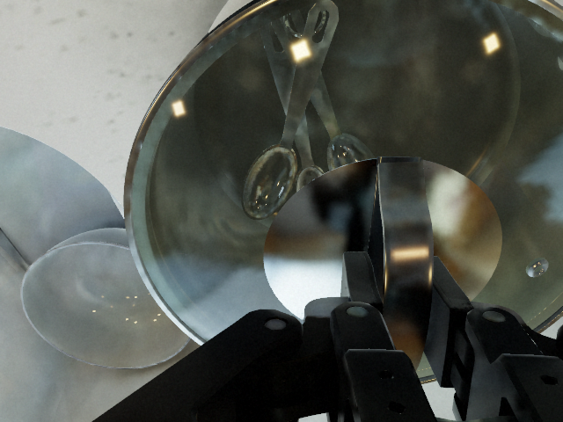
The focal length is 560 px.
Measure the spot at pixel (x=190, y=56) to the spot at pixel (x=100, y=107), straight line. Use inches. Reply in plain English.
The distance from the spot at pixel (x=190, y=56) to the spot at pixel (x=100, y=107) is 6.0 in.
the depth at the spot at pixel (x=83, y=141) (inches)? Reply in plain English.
Measured from the camera, the spot at pixel (x=83, y=141) is 11.9 in away.
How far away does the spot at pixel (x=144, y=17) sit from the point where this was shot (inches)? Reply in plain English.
As far as I can tell, the spot at pixel (x=144, y=17) is 10.4 in from the camera.
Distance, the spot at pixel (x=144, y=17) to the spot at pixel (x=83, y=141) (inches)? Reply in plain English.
The actual distance between the spot at pixel (x=144, y=17) and the spot at pixel (x=83, y=141) is close to 3.1 in.
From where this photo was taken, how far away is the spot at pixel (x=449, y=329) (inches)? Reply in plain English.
The range from the camera to the spot at pixel (x=449, y=329) is 5.2 in.
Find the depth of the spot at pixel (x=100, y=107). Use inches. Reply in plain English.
The camera sees the spot at pixel (x=100, y=107) at a depth of 11.5 in.
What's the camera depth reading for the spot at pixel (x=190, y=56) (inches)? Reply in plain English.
Looking through the camera, the spot at pixel (x=190, y=56) is about 6.1 in away.
